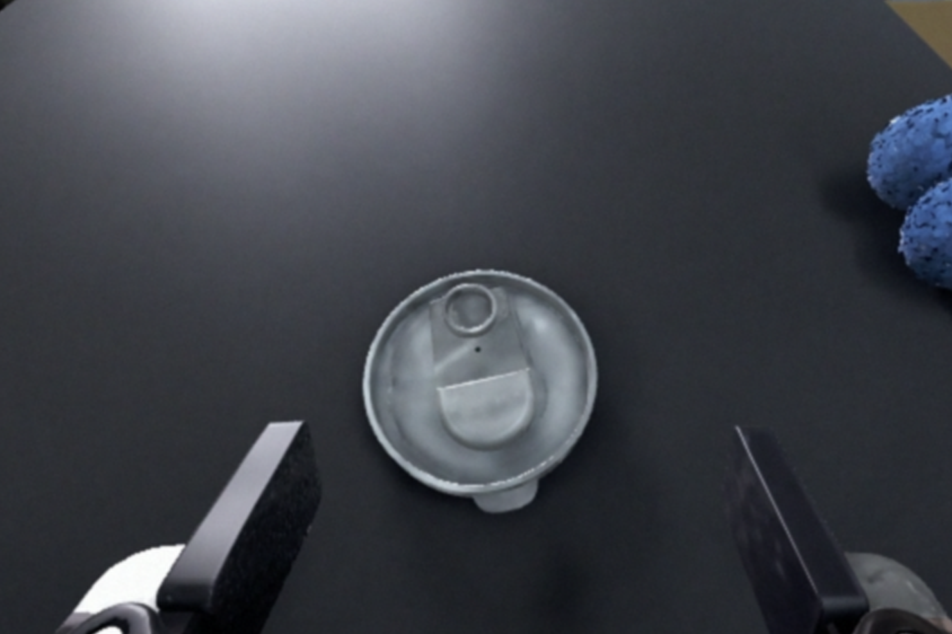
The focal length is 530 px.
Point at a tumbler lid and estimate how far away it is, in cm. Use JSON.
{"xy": [457, 408], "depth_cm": 19.2}
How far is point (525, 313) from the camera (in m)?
0.221
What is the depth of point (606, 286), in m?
0.246
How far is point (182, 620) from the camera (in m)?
0.074
